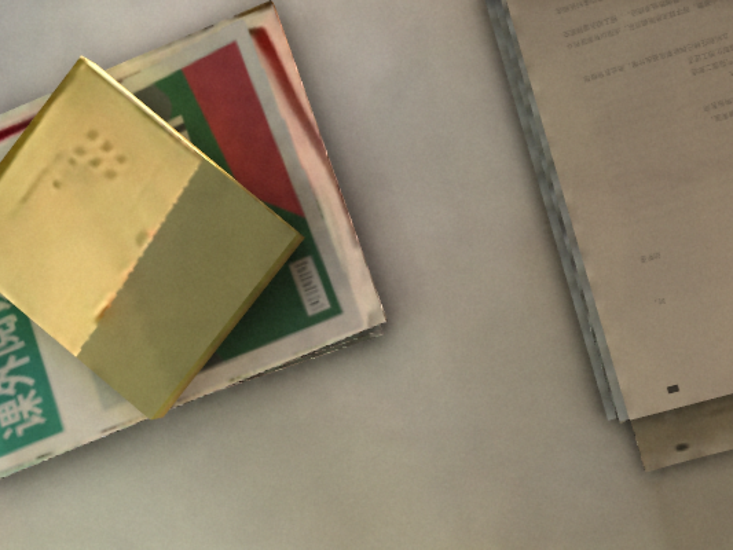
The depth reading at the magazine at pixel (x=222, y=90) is 23.1 in.
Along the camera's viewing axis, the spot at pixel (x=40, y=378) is 23.5 in out.
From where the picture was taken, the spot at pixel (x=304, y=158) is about 22.6 in away.
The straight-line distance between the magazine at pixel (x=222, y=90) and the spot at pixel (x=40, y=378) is 7.7 in.
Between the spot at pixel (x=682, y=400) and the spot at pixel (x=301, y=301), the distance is 8.3 in.
